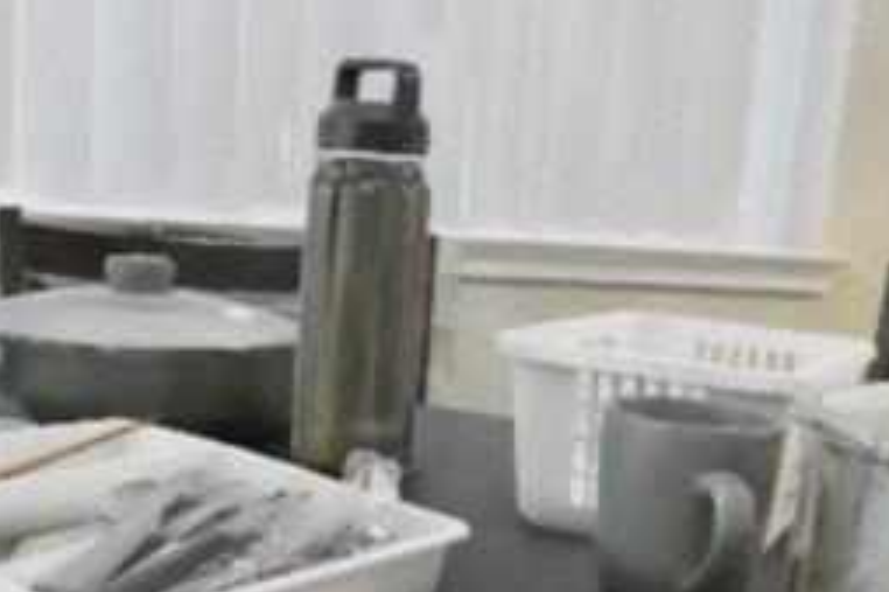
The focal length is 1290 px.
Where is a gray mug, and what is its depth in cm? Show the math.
Pixel: (726, 457)
Opposite edges: (595, 501), (765, 529)
Apparent size = √((765 − 595)² + (529 − 501)²) = 172 px
Physical size ≈ 8.1 cm
Distance from the camera = focal length × physical size / apparent size = 1290 × 8.1 / 172 = 60.8 cm
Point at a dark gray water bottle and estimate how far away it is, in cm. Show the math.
Pixel: (383, 359)
Opposite edges: (297, 311), (423, 320)
Apparent size = √((423 − 297)² + (320 − 311)²) = 126 px
Physical size ≈ 8.6 cm
Distance from the camera = focal length × physical size / apparent size = 1290 × 8.6 / 126 = 88.0 cm
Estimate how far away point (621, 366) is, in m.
0.729
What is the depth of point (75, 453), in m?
0.778
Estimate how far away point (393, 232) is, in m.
0.855
